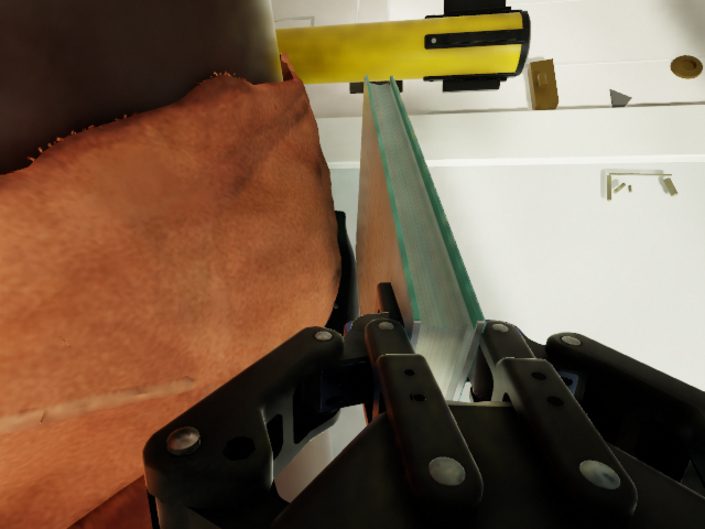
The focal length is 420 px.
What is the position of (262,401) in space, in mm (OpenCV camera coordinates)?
(-19, 30, 90)

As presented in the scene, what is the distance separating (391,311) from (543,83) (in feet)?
3.117

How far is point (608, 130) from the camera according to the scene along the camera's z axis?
0.870 m

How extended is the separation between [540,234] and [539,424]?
2.740 ft

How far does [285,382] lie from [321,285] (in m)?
0.113

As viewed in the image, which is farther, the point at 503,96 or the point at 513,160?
the point at 503,96

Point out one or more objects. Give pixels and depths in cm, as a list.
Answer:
- teal book (398, 230): 15.1 cm

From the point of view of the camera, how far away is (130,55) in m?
0.147

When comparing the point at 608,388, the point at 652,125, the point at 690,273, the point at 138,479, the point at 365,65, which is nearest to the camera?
the point at 608,388

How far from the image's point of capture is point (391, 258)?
160mm

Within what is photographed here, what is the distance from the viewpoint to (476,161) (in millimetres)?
889

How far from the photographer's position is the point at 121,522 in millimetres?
136

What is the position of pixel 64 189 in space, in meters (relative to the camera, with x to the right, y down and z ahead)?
(-0.081, -0.021, 0.118)

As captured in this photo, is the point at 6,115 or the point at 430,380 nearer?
the point at 430,380

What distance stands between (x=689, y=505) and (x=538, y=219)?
850 mm

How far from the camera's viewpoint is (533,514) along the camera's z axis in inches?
2.68

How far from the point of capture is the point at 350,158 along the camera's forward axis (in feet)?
3.038

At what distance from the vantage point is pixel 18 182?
4.42 inches
